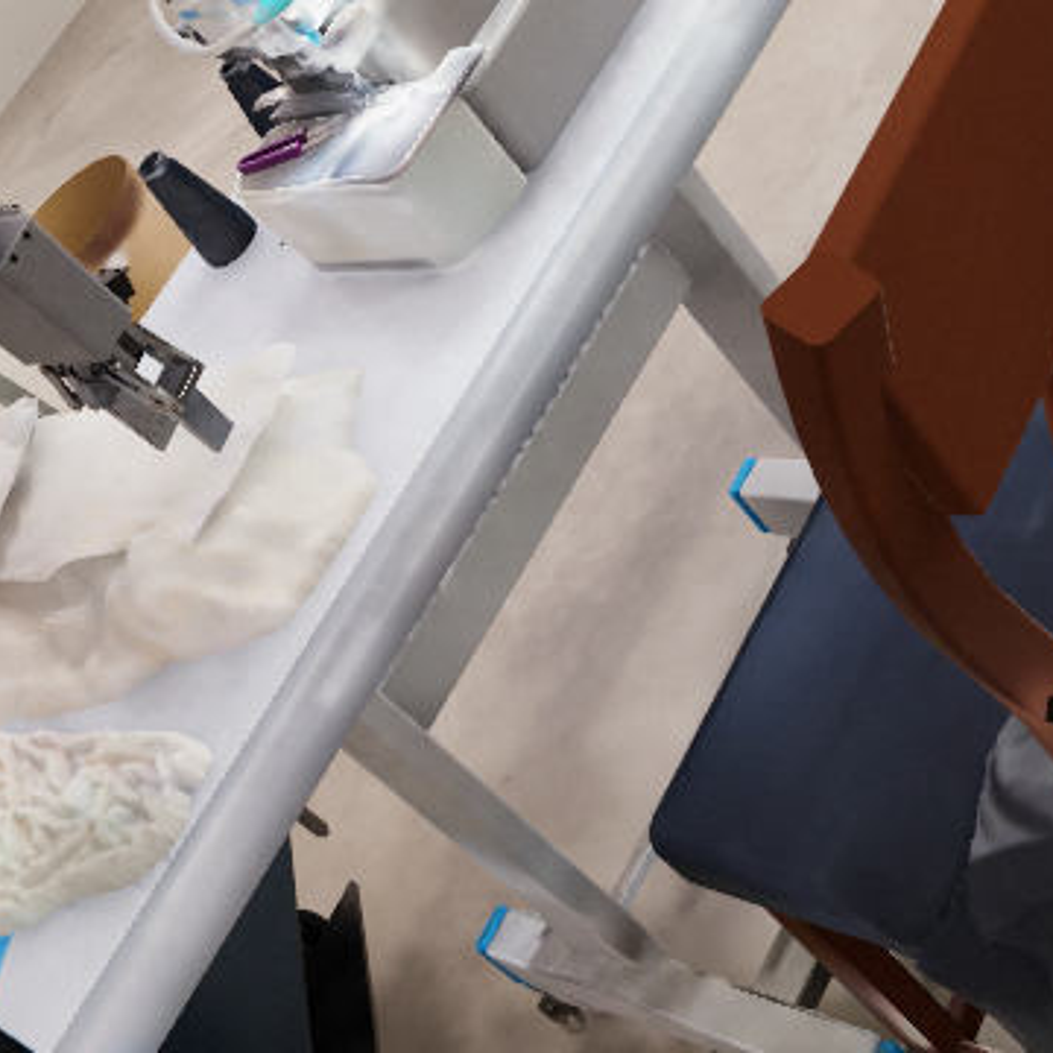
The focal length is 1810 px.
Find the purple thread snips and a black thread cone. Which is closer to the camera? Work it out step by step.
Purple thread snips: pixel (270, 153), depth ≈ 136.8 cm
Black thread cone: pixel (185, 203), depth ≈ 154.0 cm
Compare the depths: 136.8 < 154.0
Closer: purple thread snips
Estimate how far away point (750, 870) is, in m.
1.19
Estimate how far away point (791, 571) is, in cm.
132.0
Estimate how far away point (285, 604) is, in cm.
118.3
